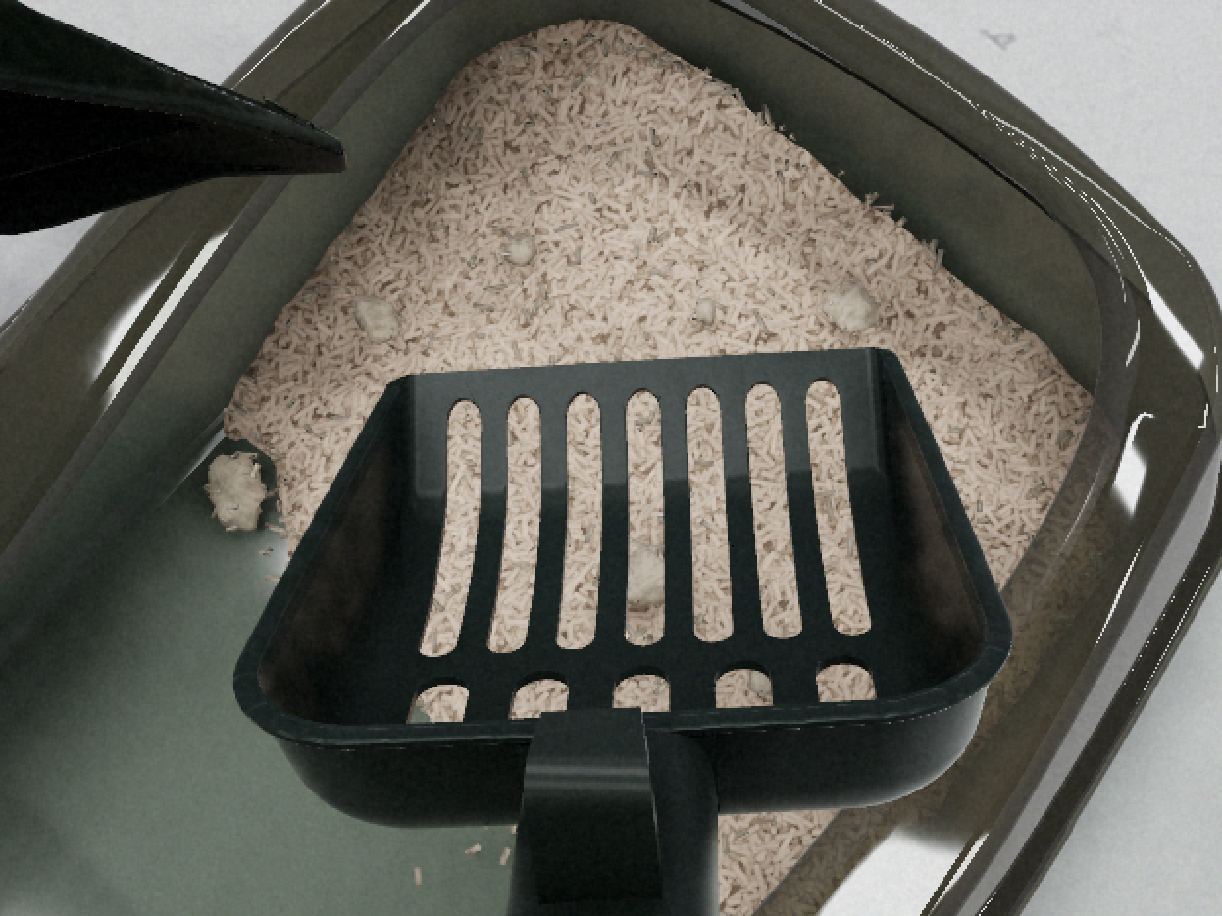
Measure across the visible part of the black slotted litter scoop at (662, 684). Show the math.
Physical size ≈ 9.2 cm
Edge pixels: (406, 829), (966, 514)
Apparent size = √((966 − 406)² + (829 − 514)²) = 643 px
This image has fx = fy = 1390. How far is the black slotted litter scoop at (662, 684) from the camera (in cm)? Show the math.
Depth = focal length × physical size ÷ apparent size = 1390 × 9.2 ÷ 643 = 19.9 cm
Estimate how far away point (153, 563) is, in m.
0.38
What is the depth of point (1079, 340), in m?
0.37
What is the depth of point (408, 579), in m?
0.25
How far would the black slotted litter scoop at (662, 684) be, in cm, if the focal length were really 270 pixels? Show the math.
Depth = focal length × physical size ÷ apparent size = 270 × 9.2 ÷ 643 = 3.9 cm
